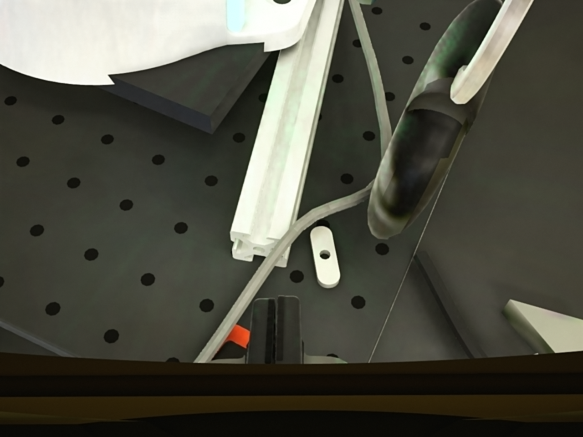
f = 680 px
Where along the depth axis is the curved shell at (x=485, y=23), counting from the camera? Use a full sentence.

In camera coordinates, the curved shell at (x=485, y=23) has a depth of 7.2 inches.

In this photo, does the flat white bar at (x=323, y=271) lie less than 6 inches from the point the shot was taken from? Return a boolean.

false

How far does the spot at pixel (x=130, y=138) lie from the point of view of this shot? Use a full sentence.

Along the camera's viewing axis, the spot at pixel (x=130, y=138) is 11.6 inches out.

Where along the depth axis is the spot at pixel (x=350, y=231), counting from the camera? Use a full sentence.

In camera coordinates, the spot at pixel (x=350, y=231) has a depth of 10.7 inches.

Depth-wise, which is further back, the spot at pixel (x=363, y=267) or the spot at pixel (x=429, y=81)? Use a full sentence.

In terms of distance to the camera, between the spot at pixel (x=363, y=267) and the spot at pixel (x=429, y=81) the larger belongs to the spot at pixel (x=363, y=267).

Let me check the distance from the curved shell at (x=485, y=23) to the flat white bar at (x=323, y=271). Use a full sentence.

The distance of the curved shell at (x=485, y=23) from the flat white bar at (x=323, y=271) is about 4.4 inches.

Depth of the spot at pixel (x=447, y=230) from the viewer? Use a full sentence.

The camera is separated from the spot at pixel (x=447, y=230) by 11.2 inches.

